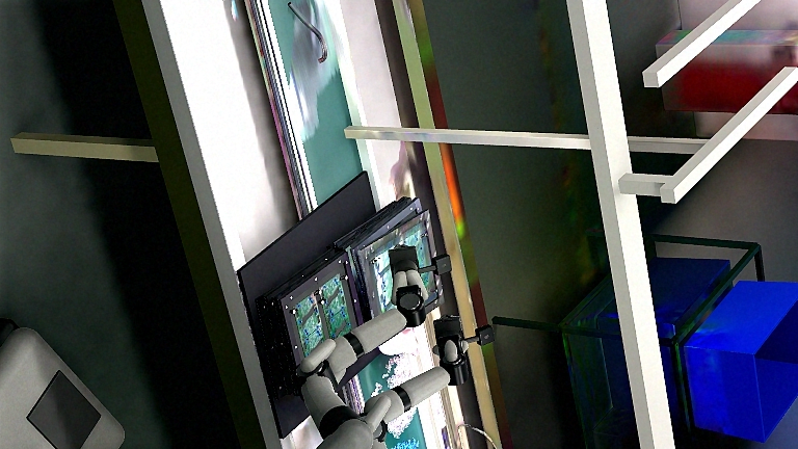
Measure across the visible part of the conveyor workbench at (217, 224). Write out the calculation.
True size ≈ 7.0 cm
Edge pixels: (204, 228), (233, 220)
Size in pixels = sqrt((233 - 204)^2 + (228 - 220)^2) = 30 px
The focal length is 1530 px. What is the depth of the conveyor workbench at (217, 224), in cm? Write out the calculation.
Distance from the camera = focal length * true size / size in pixels = 1530 * 7.0 / 30 = 357.0 cm
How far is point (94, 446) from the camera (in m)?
3.94
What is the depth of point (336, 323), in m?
3.69
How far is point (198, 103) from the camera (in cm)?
337.2
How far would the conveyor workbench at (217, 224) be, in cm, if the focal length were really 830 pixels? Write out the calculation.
Distance from the camera = focal length * true size / size in pixels = 830 * 7.0 / 30 = 193.7 cm
